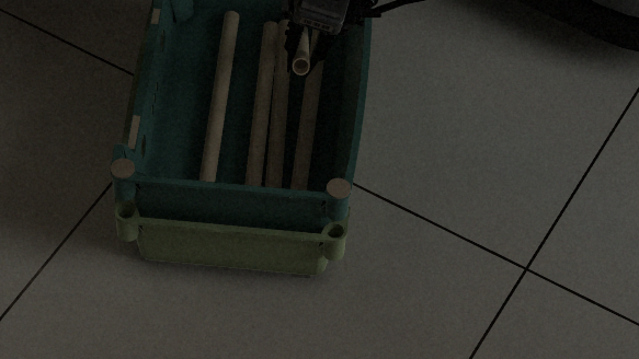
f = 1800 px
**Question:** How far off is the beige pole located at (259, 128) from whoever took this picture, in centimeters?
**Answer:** 177

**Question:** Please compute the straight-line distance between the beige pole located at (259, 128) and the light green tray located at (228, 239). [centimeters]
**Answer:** 13

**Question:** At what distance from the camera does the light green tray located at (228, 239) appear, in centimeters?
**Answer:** 171

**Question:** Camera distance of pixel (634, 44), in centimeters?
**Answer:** 187

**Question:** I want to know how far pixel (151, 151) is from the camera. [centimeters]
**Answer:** 176

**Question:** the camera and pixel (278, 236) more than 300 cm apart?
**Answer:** no

